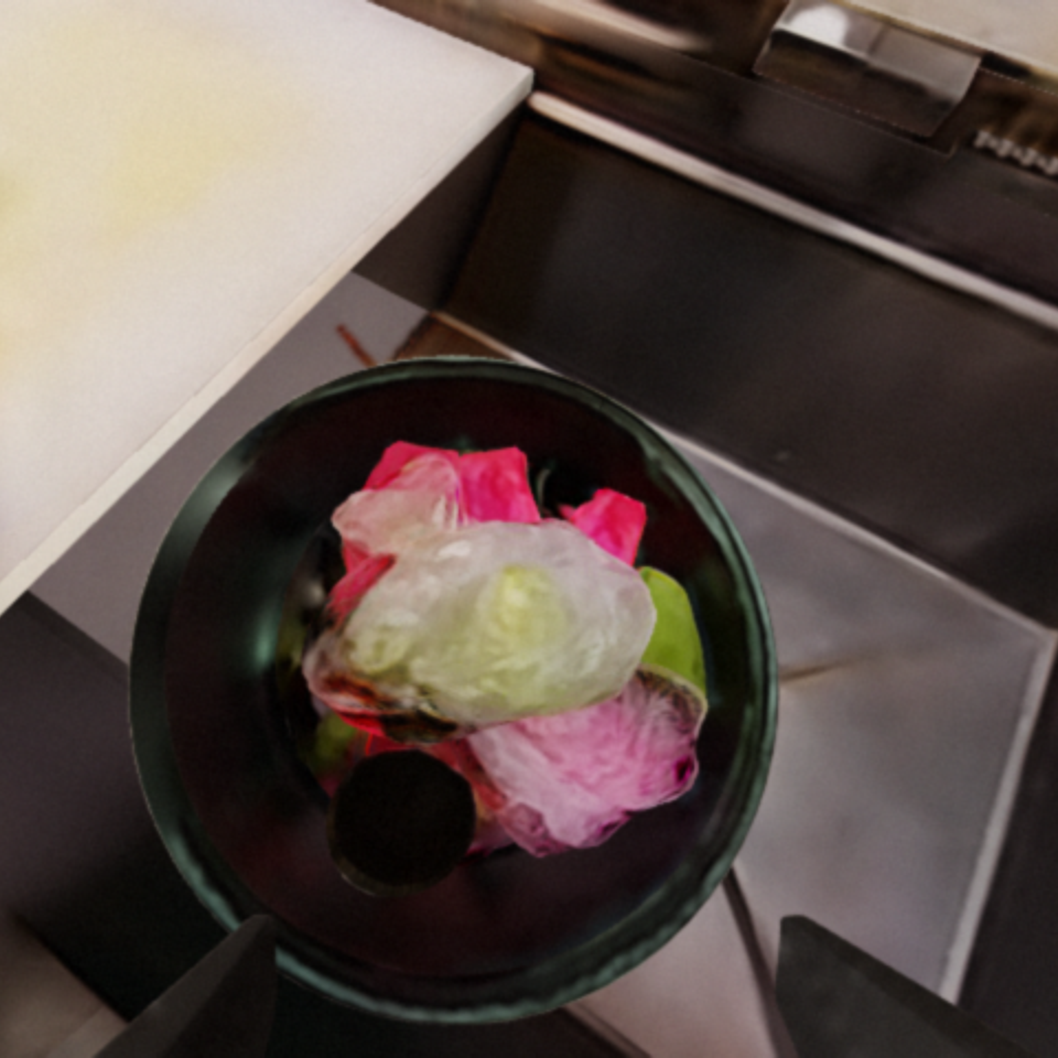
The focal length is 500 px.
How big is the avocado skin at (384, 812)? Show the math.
Real span: about 5.6 cm
Edges: (341, 780), (456, 866)
Apparent span = sqrt((456 - 341)^2 + (866 - 780)^2) = 144 px
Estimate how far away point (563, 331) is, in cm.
34.1
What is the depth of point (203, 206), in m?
0.18
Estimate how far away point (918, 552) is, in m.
0.33
